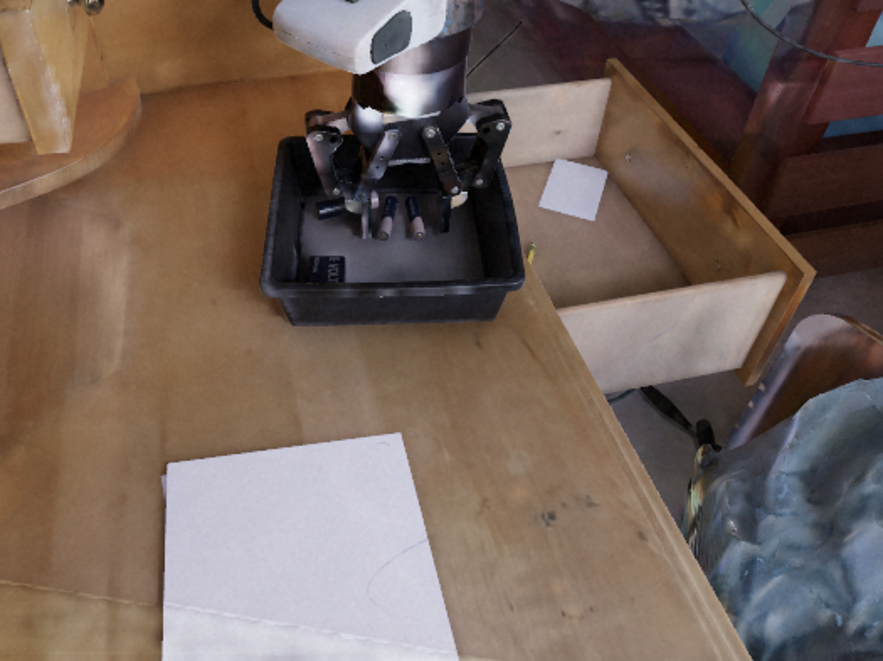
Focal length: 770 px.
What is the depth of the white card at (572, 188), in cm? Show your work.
True size: about 6.2 cm
Opposite edges: (547, 181), (600, 196)
Apparent size = sqrt((600 - 547)^2 + (196 - 181)^2) = 55 px
Depth = focal length * true size / apparent size = 770 * 6.2 / 55 = 86.8 cm
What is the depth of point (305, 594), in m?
0.39
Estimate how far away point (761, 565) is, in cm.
44.7
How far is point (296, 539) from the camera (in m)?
0.41
